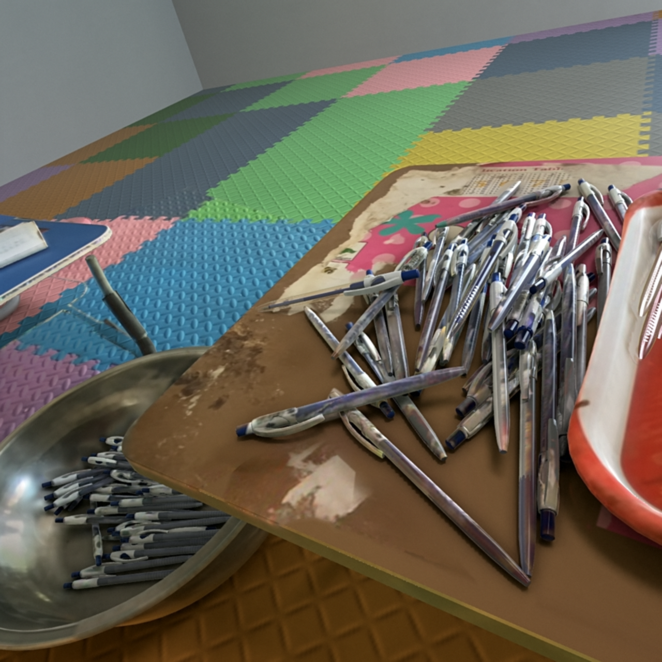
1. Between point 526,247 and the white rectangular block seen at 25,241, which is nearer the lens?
Point 526,247, by the look of it.
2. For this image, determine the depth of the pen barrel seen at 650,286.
Depth: 11.9 in.
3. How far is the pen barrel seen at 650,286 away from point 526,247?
The distance is about 4.5 in.
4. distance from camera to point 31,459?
Around 25.7 in.
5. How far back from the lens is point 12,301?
It's roughly 47.7 in from the lens.
